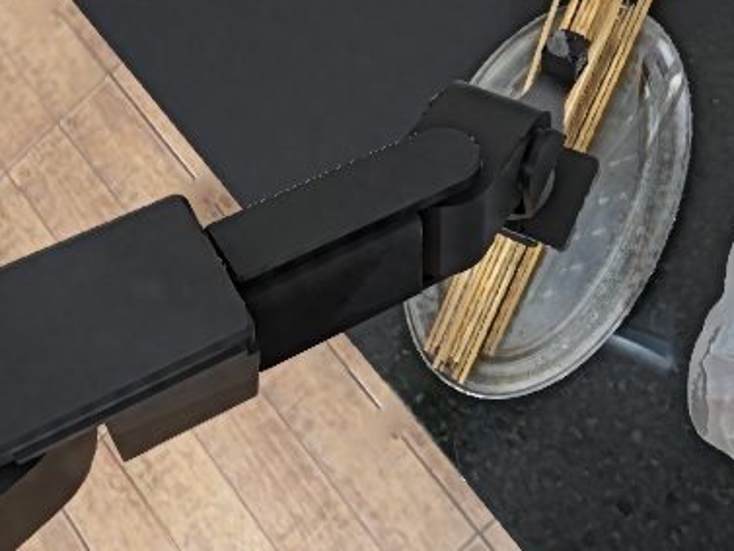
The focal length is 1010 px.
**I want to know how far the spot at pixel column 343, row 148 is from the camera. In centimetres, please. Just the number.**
87

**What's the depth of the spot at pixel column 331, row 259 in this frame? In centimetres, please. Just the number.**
50

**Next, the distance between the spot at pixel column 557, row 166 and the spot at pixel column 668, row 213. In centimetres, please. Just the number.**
14

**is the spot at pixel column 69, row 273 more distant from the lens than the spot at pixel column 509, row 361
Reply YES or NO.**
NO

